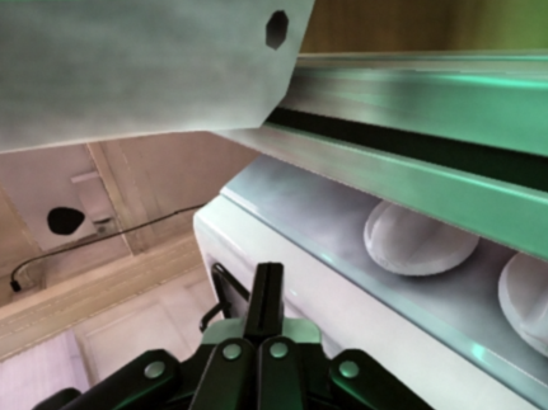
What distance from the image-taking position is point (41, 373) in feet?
3.534

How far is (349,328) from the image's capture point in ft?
0.474

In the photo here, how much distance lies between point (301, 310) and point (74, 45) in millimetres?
137

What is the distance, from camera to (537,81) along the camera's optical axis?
0.058 m

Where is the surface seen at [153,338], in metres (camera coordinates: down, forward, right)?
(0.474, 1.183, -0.419)

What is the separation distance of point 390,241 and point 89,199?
1288 mm

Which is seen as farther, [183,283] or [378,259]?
[183,283]

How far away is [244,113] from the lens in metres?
0.118

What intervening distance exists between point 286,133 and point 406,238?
6.9 cm

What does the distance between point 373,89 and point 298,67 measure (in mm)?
35

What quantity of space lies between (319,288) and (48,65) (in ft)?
0.449

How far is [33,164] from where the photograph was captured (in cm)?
118.5

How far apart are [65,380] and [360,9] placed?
4.179 feet

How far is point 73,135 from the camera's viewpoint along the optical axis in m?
0.105

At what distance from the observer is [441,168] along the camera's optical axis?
82mm

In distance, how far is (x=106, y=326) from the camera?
1268 mm

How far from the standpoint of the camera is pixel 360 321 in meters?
0.145

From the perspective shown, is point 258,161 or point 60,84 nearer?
point 60,84

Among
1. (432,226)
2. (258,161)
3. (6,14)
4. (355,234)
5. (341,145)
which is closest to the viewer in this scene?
(6,14)

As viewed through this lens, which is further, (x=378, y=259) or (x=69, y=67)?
(x=378, y=259)

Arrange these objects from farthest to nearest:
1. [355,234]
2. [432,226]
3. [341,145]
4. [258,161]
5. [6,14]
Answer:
[258,161]
[355,234]
[432,226]
[341,145]
[6,14]

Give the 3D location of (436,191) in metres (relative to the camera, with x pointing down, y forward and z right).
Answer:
(-0.003, 0.083, 0.042)

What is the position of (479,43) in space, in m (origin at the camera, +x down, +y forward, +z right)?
(-0.048, 0.097, 0.062)
